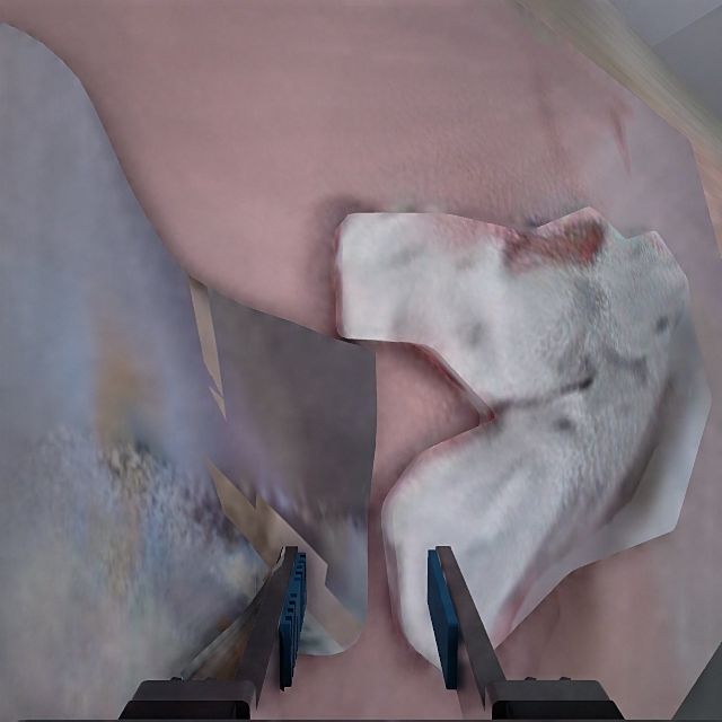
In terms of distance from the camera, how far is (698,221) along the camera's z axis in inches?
31.82

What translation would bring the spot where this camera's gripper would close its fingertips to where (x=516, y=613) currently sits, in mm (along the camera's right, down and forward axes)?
(84, 59, 92)

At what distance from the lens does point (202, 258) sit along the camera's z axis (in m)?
0.220

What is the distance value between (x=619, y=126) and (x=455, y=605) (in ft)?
2.182

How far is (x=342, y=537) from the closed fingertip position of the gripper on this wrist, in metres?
0.023

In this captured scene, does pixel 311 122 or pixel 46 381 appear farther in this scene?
pixel 311 122

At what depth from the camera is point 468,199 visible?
0.371 meters

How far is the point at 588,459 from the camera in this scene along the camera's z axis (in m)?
0.370

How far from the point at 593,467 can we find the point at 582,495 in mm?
26

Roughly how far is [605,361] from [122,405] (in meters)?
0.350

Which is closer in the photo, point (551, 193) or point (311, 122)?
point (311, 122)

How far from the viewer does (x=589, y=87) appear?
0.594 m

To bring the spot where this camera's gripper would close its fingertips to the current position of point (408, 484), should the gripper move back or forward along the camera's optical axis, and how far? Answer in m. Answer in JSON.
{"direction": "forward", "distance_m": 0.056}

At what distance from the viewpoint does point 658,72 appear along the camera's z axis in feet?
2.818

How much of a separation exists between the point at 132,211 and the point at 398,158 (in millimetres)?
186

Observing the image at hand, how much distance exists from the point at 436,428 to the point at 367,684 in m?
0.130

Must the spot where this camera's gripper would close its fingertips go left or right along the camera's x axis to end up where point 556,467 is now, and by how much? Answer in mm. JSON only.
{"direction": "right", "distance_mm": 125}

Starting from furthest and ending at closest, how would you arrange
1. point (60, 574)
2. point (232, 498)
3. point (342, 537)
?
point (342, 537)
point (232, 498)
point (60, 574)

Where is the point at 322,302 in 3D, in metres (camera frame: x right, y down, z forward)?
(-0.019, -0.029, 0.259)

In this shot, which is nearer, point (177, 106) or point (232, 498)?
point (232, 498)

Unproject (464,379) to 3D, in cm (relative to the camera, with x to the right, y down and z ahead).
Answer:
(6.0, 1.1, 30.5)

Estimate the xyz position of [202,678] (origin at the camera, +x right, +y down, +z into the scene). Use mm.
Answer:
(-47, 94, 155)

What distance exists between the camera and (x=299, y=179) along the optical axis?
0.873 ft

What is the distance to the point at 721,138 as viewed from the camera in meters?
1.120

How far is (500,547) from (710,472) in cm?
46.6

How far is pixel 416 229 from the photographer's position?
0.300m

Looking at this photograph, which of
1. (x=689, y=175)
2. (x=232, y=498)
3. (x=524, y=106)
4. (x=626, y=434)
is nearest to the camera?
(x=232, y=498)
